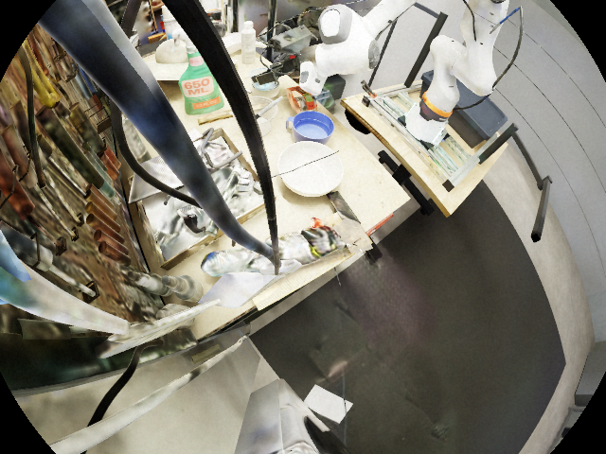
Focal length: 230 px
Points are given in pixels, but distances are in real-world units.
[request] Determine the distance from the spot at x=423, y=20 to the spot at x=310, y=362.
[reply] Approx. 2.795 m
[request] Determine the distance from the spot at x=230, y=94 to the spot at x=301, y=243.
[reply] Approx. 0.407 m
[request] Determine the distance from the spot at x=453, y=292 to the spot at x=478, y=89.
[reply] Approx. 1.482 m
[request] What's the camera depth reading for the spot at x=151, y=232?
[reply] Approx. 0.428 m
[request] For this image, determine the depth of the spot at x=230, y=94.
[reply] Approx. 0.030 m
